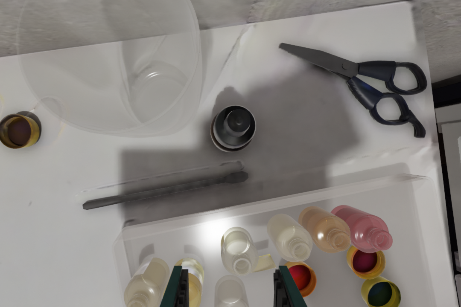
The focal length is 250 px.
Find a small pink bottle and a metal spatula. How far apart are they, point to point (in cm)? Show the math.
Small pink bottle: at (370, 233), depth ≈ 16.0 cm
Metal spatula: at (204, 183), depth ≈ 20.0 cm
Difference in the image plane ≈ 11.1 cm
Depth difference = 20.0 − 16.0 = 4.0 cm
Straight-line distance = √(difference in the image plane² + depth difference²) = √(11.1² + 4.0²) = 11.8 cm
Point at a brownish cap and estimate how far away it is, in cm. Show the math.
Location: (14, 125)
Edges: (18, 114), (18, 148)
Apparent size = 148 − 114 = 34 px
Actual size ≈ 2.6 cm
Depth = focal length × actual size / apparent size = 250 × 2.6 / 34 = 19.1 cm
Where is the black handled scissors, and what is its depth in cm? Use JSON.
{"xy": [371, 95], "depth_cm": 19.9}
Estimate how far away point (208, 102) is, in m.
0.205
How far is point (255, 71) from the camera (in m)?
0.205
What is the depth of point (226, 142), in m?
0.135
